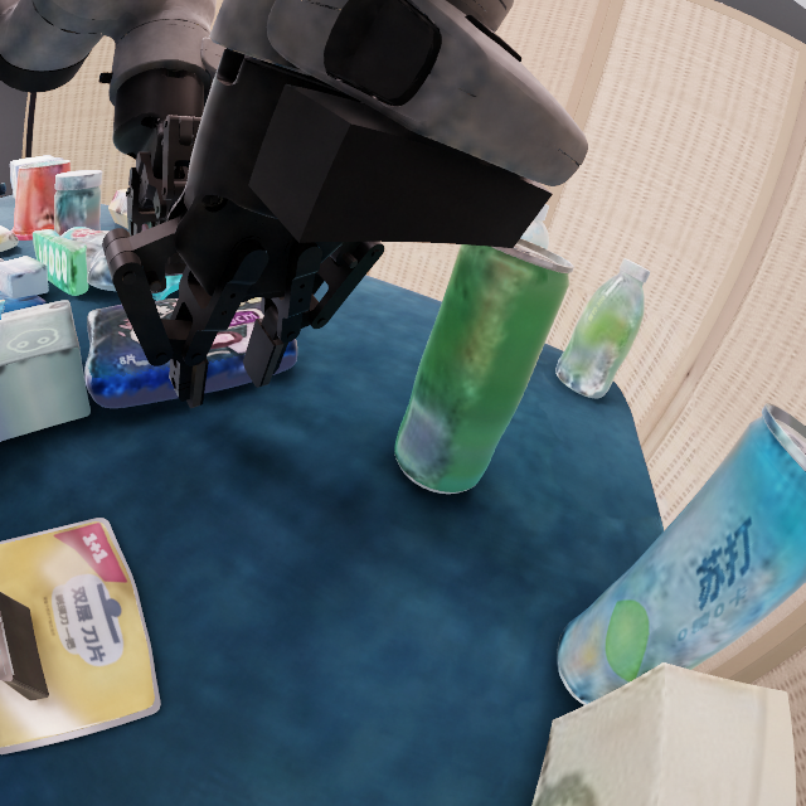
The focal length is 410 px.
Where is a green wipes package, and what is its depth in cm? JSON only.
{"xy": [68, 266], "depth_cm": 28.7}
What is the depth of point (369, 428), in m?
0.27
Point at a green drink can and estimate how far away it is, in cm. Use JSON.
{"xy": [508, 320], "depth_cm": 17.4}
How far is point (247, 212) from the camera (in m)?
0.13
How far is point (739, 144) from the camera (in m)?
0.60
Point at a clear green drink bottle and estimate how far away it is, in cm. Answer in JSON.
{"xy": [601, 346], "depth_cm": 37.3}
